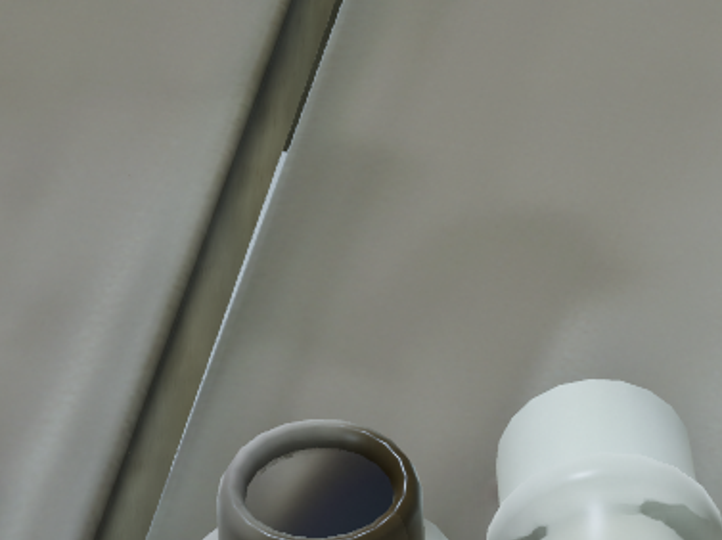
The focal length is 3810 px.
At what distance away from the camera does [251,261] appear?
540 millimetres

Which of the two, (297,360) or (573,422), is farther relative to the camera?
(297,360)

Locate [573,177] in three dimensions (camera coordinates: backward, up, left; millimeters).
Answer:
(-553, 13, -31)

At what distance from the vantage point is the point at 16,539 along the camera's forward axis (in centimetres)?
50.1

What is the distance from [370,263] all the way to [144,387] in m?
0.038

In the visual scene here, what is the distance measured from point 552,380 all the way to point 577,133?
0.056 metres

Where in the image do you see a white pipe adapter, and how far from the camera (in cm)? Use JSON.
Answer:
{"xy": [571, 531], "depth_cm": 45.9}

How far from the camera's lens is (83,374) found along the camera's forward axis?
20.70 inches

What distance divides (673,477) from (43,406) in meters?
0.100

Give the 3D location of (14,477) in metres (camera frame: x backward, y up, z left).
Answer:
(-0.510, -0.028, 0.046)

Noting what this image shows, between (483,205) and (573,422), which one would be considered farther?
(483,205)

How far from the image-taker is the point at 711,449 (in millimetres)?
506

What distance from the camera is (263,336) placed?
52.7 cm

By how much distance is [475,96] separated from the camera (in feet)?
1.868

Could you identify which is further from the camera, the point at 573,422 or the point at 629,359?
the point at 629,359

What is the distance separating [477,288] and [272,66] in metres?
0.068

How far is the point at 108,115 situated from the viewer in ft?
1.873

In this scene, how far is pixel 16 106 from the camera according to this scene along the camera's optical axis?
57.3 centimetres
